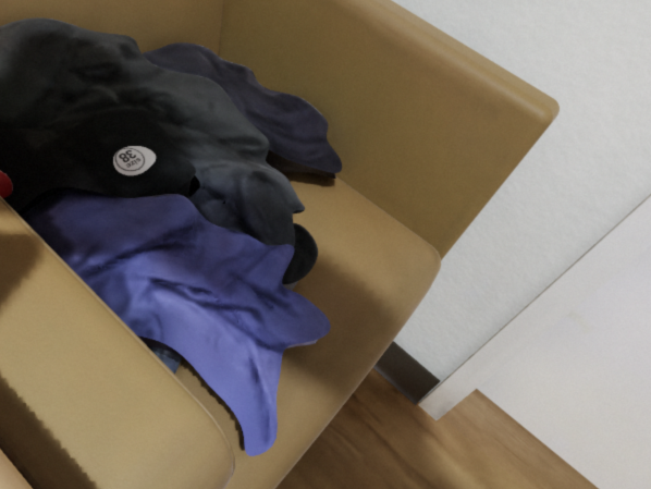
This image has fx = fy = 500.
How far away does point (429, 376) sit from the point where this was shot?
Roughly 1097 mm.
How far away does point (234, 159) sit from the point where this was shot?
Roughly 585 mm.
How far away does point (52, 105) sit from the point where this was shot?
Roughly 497 mm.
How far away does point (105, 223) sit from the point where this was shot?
Roughly 389 mm.
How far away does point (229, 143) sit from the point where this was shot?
Roughly 612 mm.
